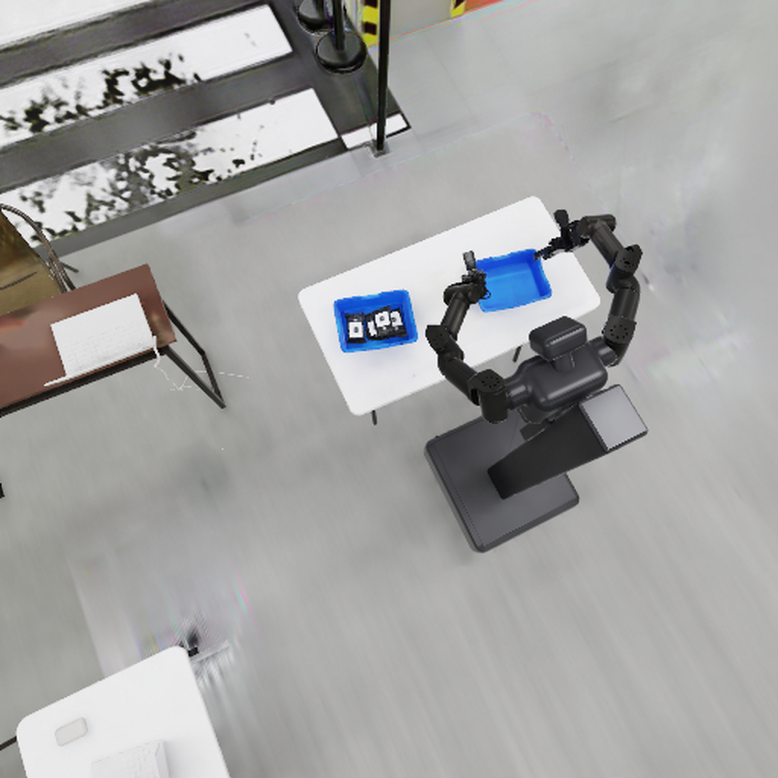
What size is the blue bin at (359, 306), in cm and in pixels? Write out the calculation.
True size ≈ 31.5 cm
Opposite edges: (337, 327), (413, 315)
Size in pixels = √((413 - 337)² + (327 - 315)²) = 77 px
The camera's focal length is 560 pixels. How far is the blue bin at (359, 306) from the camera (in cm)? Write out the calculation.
Distance = focal length × true size / size in pixels = 560 × 31.5 / 77 = 229.1 cm
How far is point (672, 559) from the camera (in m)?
2.897
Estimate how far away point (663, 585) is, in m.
2.859
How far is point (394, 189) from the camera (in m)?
3.406
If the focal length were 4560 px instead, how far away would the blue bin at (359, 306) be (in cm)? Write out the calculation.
Distance = focal length × true size / size in pixels = 4560 × 31.5 / 77 = 1865.5 cm
